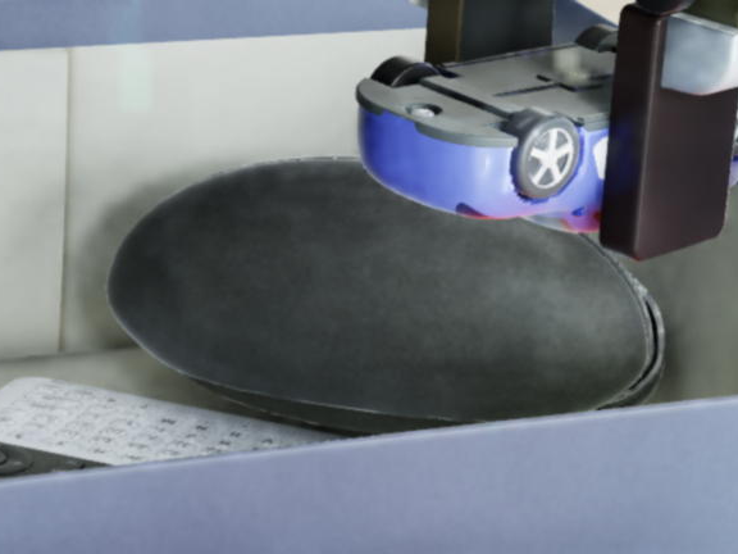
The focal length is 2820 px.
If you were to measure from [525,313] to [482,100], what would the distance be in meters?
0.358

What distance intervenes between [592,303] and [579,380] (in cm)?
2.1

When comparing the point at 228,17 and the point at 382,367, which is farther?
the point at 228,17

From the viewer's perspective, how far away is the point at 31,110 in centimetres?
83.0

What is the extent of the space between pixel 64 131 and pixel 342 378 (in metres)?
0.124

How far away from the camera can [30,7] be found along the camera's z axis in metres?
0.821

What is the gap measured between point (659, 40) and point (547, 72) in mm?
32

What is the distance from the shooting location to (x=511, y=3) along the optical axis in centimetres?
42.9

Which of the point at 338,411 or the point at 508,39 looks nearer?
the point at 508,39

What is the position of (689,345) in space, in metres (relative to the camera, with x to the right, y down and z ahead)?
(0.091, 0.019, 0.796)

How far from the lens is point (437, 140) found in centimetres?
39.5

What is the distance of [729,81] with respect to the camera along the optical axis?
39.2 centimetres

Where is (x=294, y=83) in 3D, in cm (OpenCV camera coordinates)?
(-2.3, -5.9, 86.1)

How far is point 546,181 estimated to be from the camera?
0.400m

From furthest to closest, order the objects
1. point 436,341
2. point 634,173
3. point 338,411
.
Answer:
point 338,411 → point 436,341 → point 634,173

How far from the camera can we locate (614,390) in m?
0.772

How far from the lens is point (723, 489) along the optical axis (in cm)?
59.2

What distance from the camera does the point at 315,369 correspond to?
778mm

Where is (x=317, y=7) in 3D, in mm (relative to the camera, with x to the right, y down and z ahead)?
(-16, -82, 855)

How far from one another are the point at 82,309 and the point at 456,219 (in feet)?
0.493

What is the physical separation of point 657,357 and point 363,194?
9.8 centimetres

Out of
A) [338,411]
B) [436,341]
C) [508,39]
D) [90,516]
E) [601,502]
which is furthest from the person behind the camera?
[338,411]

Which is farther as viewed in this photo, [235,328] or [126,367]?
[126,367]
